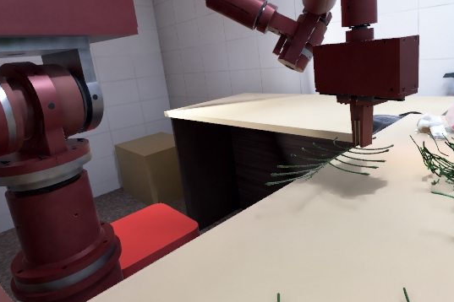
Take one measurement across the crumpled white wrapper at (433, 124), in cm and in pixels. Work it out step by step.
True span ≈ 5.6 cm
Edges: (418, 120), (444, 128)
Span in pixels = √((444 − 418)² + (128 − 120)²) = 27 px
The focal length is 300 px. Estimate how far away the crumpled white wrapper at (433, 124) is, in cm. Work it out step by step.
Distance = focal length × true span ÷ span in pixels = 300 × 5.6 ÷ 27 = 62.2 cm
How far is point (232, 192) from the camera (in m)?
1.95
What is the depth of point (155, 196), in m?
2.11
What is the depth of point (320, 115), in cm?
109.5
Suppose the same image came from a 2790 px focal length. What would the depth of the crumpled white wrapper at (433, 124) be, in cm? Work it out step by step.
Distance = focal length × true span ÷ span in pixels = 2790 × 5.6 ÷ 27 = 578.7 cm
